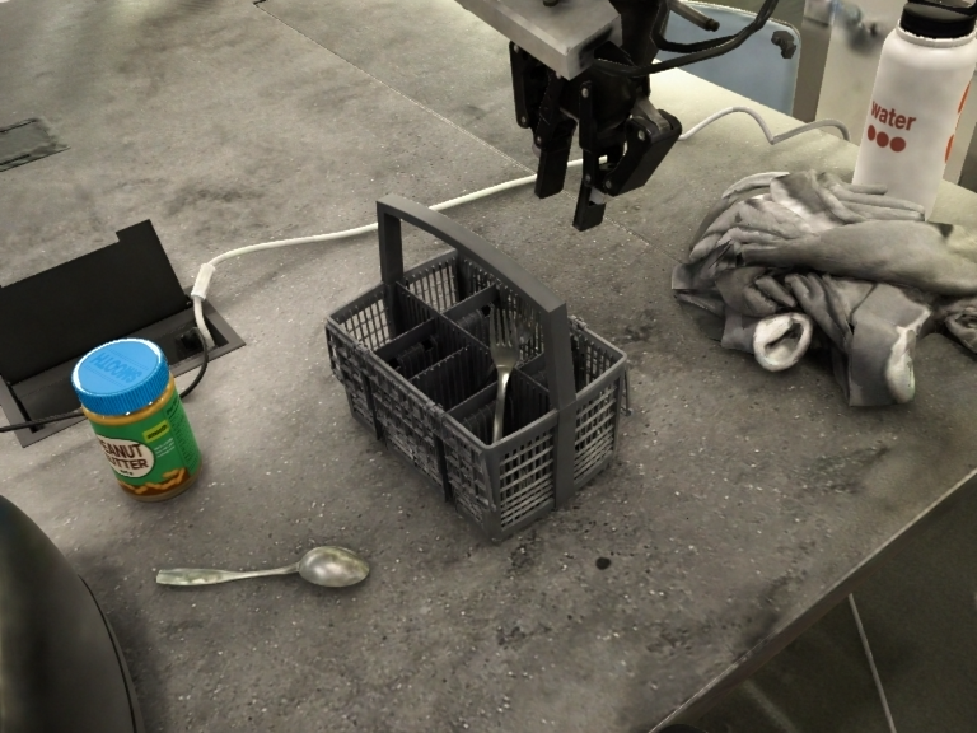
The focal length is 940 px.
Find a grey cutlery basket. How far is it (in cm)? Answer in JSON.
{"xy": [407, 410], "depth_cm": 74.6}
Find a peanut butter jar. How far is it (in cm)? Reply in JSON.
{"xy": [144, 453], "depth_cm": 76.8}
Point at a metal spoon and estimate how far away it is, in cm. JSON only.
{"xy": [328, 561], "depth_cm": 73.1}
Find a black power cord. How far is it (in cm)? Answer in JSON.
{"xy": [194, 340], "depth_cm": 98.9}
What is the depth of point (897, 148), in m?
0.99
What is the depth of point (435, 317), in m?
0.80
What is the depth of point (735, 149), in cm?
121.9
